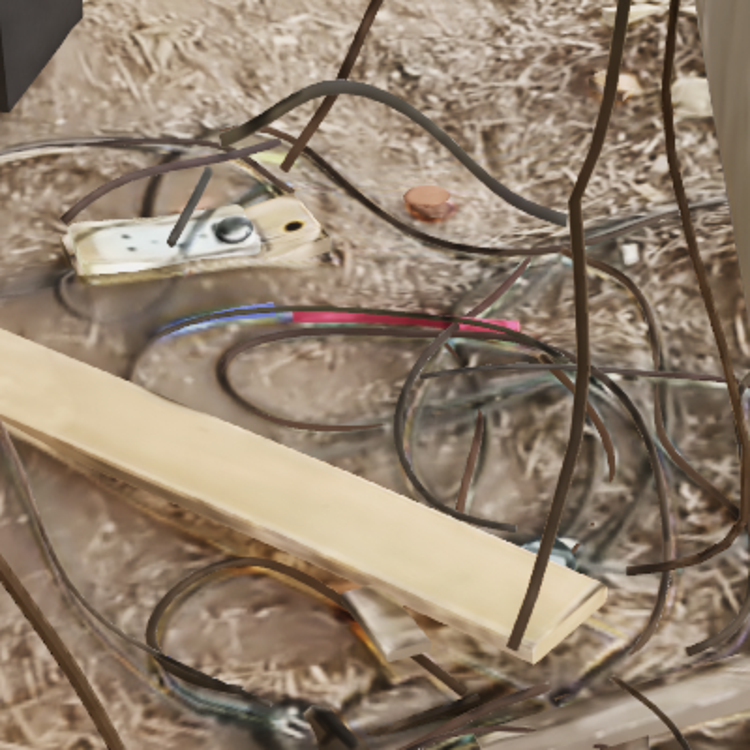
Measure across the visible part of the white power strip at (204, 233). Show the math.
True size ≈ 17.6 cm
Edges: (60, 243), (320, 225)
Size in the image = √((320 − 60)² + (243 − 225)²) = 261 px
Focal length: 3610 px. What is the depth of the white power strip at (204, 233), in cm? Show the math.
Depth = focal length × true size / size in the image = 3610 × 17.6 / 261 = 243.4 cm
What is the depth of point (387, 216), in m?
2.532
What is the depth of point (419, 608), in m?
2.112
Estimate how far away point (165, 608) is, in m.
2.126
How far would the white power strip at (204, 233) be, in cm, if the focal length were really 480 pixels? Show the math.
Depth = focal length × true size / size in the image = 480 × 17.6 / 261 = 32.4 cm
